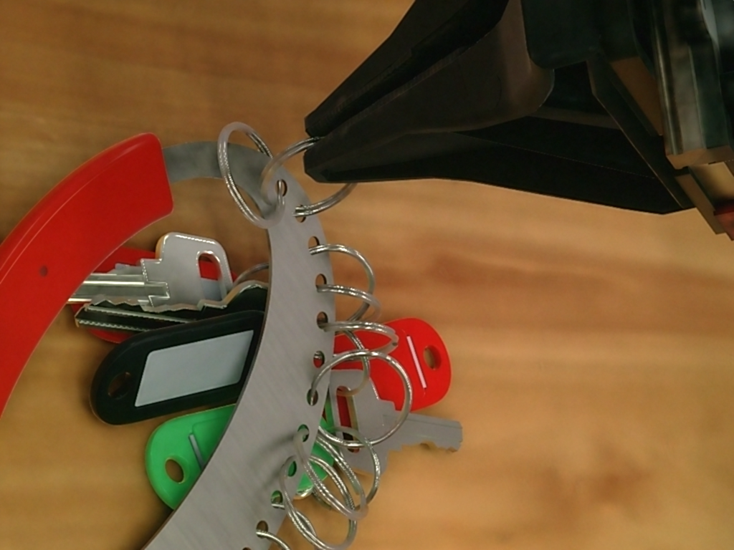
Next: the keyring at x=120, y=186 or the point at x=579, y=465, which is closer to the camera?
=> the keyring at x=120, y=186
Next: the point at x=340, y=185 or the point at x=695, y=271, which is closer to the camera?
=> the point at x=340, y=185
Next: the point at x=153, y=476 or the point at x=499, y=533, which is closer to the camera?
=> the point at x=153, y=476
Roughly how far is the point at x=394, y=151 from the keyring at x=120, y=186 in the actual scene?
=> around 2.3 in
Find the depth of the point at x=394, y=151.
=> around 18.9 in
